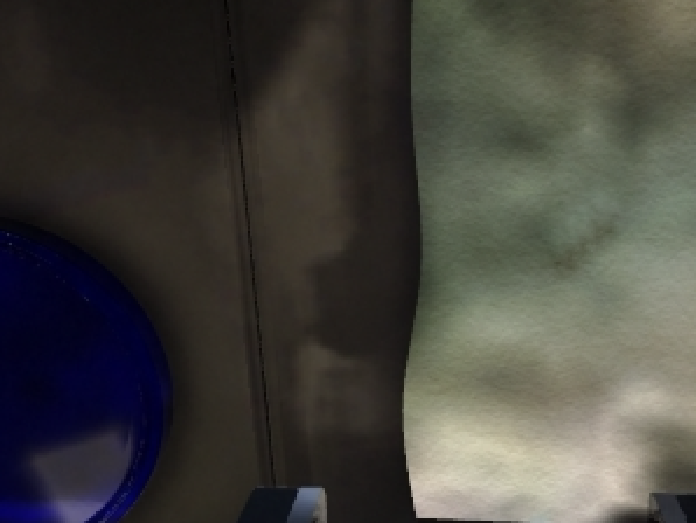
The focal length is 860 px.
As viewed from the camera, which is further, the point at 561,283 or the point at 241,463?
the point at 241,463

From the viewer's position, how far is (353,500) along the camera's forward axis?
8.76 inches

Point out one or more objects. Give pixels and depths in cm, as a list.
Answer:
- blue round lid (19, 412): 21.4 cm

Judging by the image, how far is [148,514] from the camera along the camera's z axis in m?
0.230

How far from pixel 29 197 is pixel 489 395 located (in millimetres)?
117

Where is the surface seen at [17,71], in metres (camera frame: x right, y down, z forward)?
(-0.072, -0.042, 0.203)

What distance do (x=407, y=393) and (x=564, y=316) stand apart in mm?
43

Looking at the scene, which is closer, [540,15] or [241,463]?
[540,15]

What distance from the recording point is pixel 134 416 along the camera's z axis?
0.212m

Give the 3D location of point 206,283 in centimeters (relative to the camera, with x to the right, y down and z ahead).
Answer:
(-3.3, 0.5, 21.1)

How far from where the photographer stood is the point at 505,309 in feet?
0.658

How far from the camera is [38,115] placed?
0.672 ft

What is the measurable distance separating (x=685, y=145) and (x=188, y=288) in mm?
121

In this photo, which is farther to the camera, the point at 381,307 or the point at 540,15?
the point at 381,307

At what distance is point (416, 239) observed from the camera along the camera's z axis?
0.202 meters

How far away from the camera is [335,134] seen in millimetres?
197

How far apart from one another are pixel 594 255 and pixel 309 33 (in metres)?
0.082

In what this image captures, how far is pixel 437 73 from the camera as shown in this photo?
18.5cm
